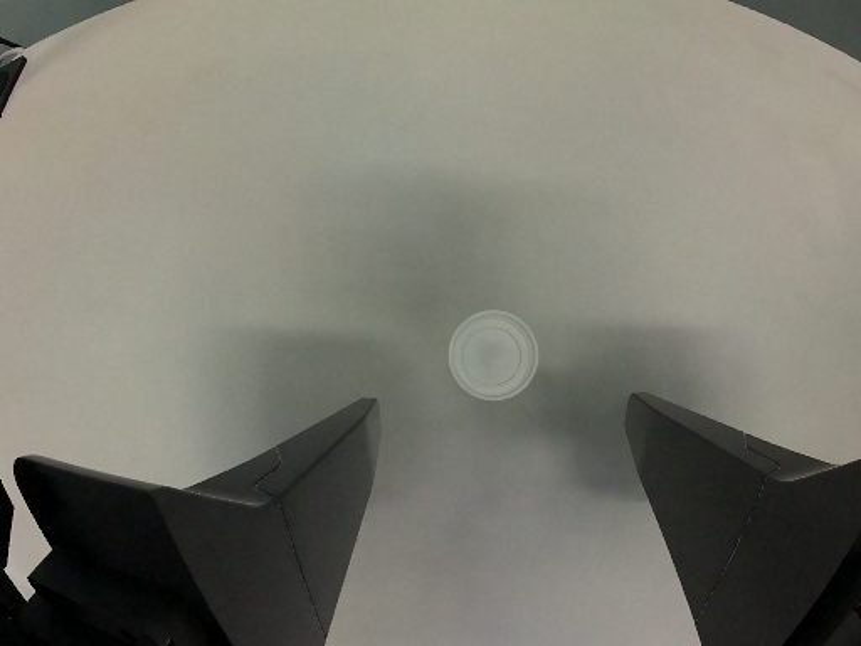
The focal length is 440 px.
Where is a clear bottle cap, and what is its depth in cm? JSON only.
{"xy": [485, 365], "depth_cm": 15.4}
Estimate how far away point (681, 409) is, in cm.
8.3
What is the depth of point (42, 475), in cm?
3.4
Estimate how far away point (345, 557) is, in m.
0.078
